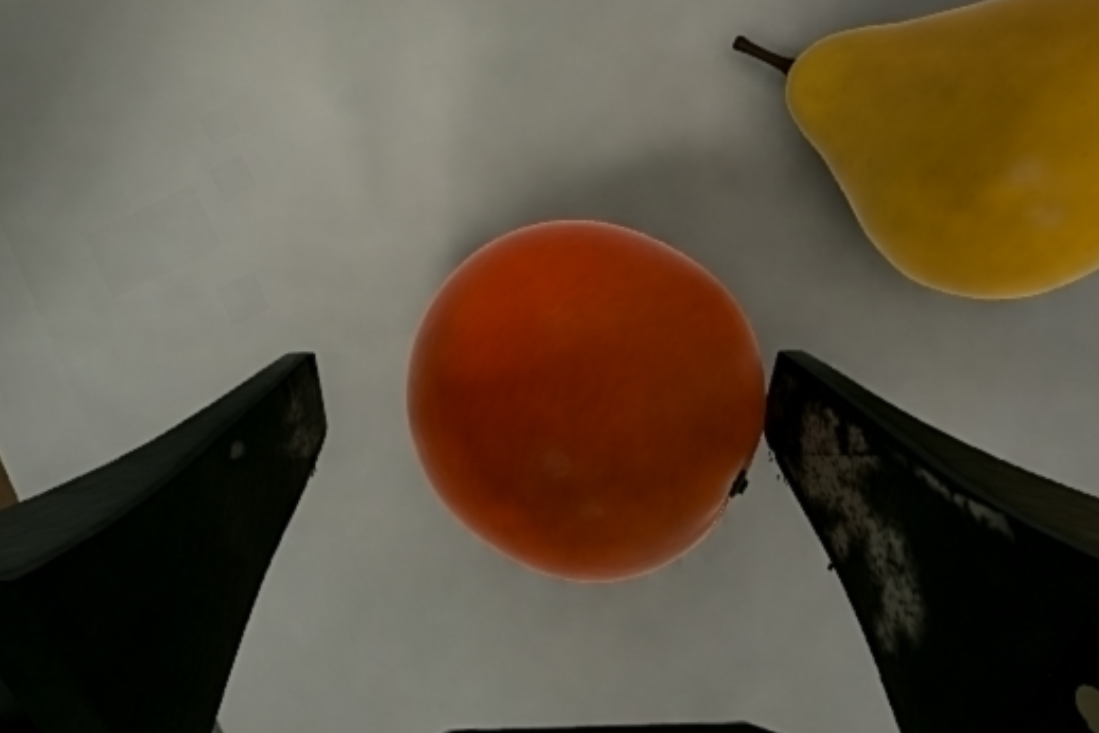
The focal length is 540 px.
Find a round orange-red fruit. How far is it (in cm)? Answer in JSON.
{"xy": [621, 371], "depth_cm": 8.7}
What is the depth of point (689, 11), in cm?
17.1
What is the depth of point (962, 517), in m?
0.070
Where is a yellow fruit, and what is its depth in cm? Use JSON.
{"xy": [1066, 113], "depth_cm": 10.2}
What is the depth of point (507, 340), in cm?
9.3
